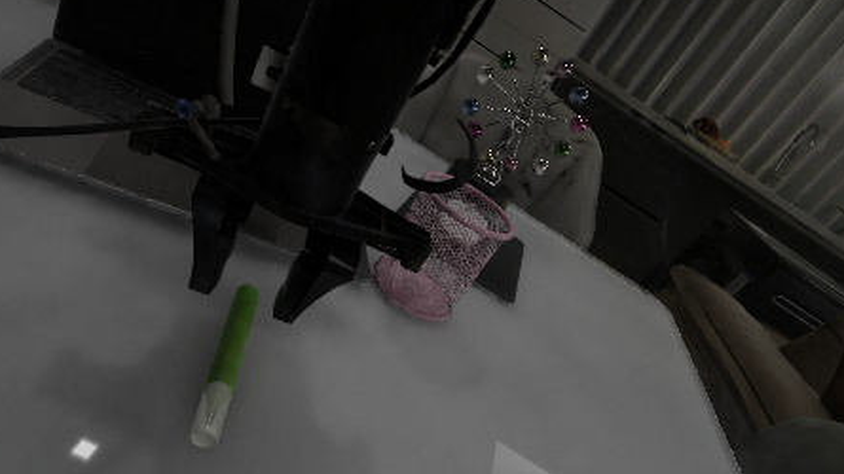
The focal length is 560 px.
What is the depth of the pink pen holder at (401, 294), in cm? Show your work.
Real span ≈ 12.4 cm
Edges: (394, 303), (483, 193)
Apparent span = √((483 - 394)² + (303 - 193)²) = 141 px
Depth = focal length × real span / apparent span = 560 × 12.4 / 141 = 49.2 cm
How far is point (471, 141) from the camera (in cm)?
27.0
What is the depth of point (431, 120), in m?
1.022
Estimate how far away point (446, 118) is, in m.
1.026
